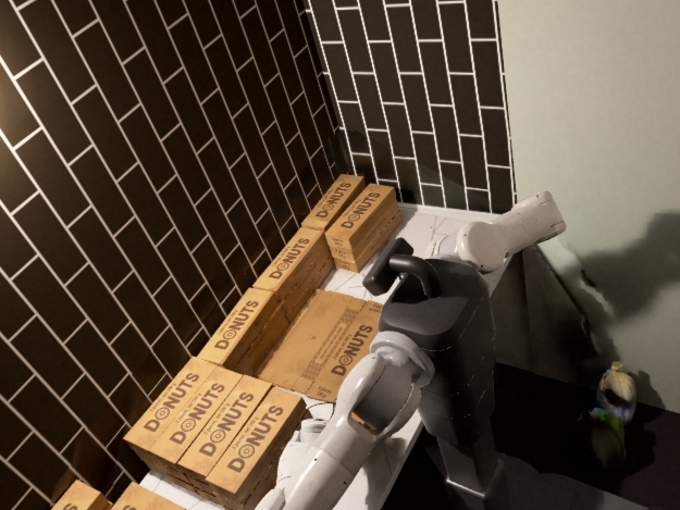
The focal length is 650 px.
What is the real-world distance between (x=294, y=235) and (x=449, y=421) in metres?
0.945

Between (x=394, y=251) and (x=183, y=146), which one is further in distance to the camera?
(x=183, y=146)

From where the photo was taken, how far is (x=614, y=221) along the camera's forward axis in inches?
74.28

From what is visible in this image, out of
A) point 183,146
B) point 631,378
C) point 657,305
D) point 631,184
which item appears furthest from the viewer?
point 631,378

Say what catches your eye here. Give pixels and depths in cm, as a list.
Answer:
- pale rounded bag [618,398]: 219.5 cm

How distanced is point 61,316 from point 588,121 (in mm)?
1388

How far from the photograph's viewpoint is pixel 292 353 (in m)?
1.918

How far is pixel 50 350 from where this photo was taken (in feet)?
4.712

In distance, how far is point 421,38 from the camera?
1.819m

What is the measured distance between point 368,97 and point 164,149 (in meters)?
0.730

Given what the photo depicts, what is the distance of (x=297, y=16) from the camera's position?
1959 mm

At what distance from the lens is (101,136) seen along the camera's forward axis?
4.775 feet

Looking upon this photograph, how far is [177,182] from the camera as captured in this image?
65.69 inches

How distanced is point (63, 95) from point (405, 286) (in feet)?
2.666

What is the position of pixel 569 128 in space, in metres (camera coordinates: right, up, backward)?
(0.620, 0.341, -1.757)

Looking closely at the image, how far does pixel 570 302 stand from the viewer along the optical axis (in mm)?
2203

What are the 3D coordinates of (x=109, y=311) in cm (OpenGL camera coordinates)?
(-54.9, -13.5, -155.3)

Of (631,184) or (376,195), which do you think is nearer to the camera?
(631,184)
